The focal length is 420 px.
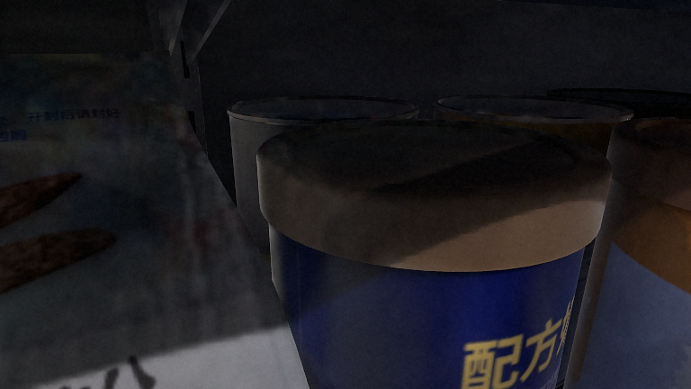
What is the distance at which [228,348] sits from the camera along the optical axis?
136mm

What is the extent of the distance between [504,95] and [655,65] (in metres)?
0.363

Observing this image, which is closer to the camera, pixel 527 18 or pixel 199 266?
pixel 199 266

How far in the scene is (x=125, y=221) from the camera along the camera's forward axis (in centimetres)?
15.0

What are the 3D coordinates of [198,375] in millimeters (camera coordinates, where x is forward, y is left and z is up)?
(127, 45, -55)

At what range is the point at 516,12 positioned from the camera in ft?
1.430

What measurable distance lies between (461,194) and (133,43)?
286 millimetres

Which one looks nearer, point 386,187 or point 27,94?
point 386,187

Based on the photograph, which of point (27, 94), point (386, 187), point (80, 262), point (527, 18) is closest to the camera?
point (386, 187)

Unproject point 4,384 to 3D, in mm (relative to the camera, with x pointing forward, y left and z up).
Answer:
(112, 91, -51)

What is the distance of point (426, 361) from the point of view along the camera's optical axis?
0.126m

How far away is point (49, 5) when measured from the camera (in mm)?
274

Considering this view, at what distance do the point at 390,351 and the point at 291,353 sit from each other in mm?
38

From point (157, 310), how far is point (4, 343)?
0.130ft

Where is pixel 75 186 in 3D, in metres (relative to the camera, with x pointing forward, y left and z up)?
(0.154, 0.099, 0.003)

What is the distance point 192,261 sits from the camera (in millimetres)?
149

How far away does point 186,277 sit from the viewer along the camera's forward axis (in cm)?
14.4

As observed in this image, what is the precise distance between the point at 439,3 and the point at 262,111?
8.97 inches

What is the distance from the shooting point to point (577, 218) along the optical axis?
0.388 feet

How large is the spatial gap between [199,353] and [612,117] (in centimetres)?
24.1

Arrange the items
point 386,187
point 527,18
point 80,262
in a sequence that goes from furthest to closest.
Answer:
1. point 527,18
2. point 80,262
3. point 386,187

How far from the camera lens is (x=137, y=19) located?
0.297 meters
